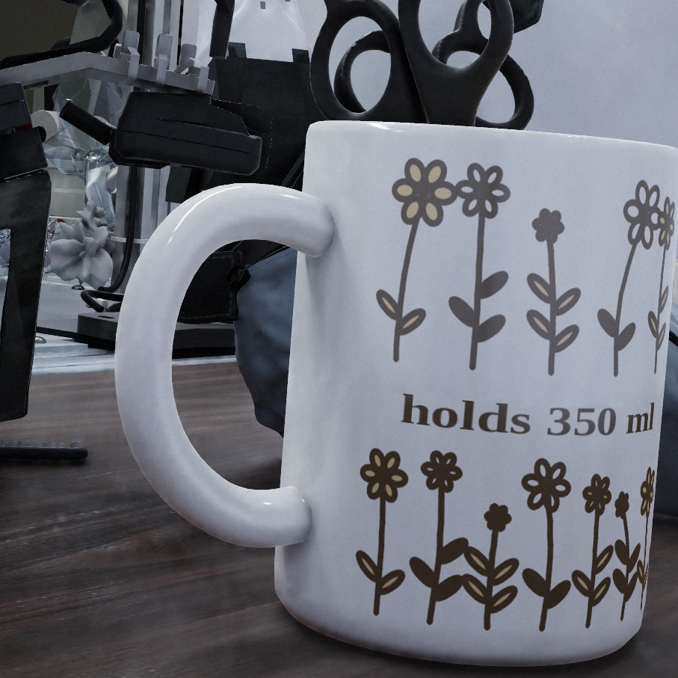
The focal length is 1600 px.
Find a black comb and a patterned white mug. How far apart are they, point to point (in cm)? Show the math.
Black comb: pixel (34, 454), depth ≈ 53.2 cm
Patterned white mug: pixel (467, 312), depth ≈ 33.1 cm
Gap across the image ≈ 13.6 cm
Depth gap = 53.2 - 33.1 = 20.1 cm
Distance = sqrt(gap across the image^2 + depth gap^2) = sqrt(13.6^2 + 20.1^2) = 24.3 cm
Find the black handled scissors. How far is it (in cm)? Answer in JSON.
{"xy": [406, 90], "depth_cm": 36.9}
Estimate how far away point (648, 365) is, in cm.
34.9
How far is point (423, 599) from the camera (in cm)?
33.6
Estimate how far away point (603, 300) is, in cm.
33.7
